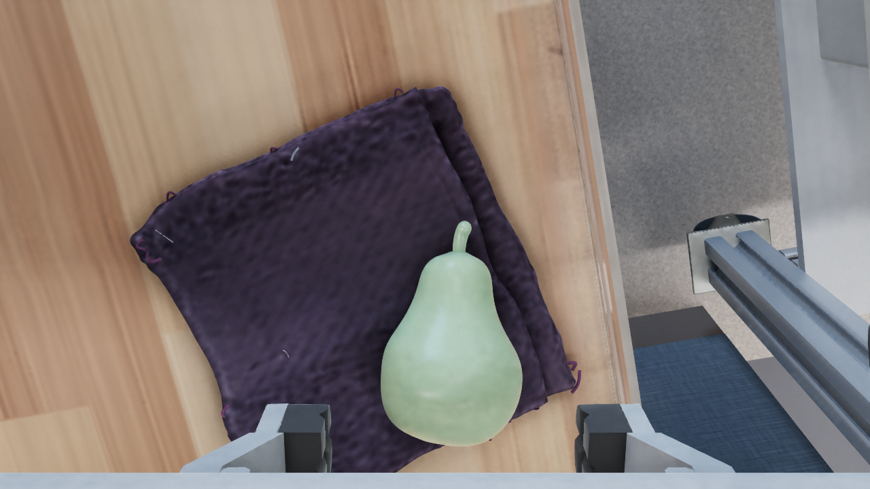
- Does the spot at pixel <348, 150> sit on the left-hand side of the gripper in this picture?
= yes
- How far forward must the end effector still travel before its fingertips come level with the spot at pixel <348, 150>? In cm, please. Round it. Leave out the unit.
= 5
- Is the spot at pixel <418, 299> still farther away than 1.5 cm along the line the tool tip is pointing?
= yes
- Does aligning the hand with the spot at pixel <383, 79> involve moving right?
= no
- Is the robot's tool lined up with the spot at pixel <418, 299>, allowing 1 cm of error?
= no
- Looking at the wrist camera feed, what's the up/down separation between the spot at pixel <348, 150> and the gripper's pointing line? In cm, please. Round it.
= 6 up
- Please estimate how far the spot at pixel <383, 79> lies ahead of the gripper tips along its pointing axis. In cm, please. Round it. Leave out the unit.
= 6
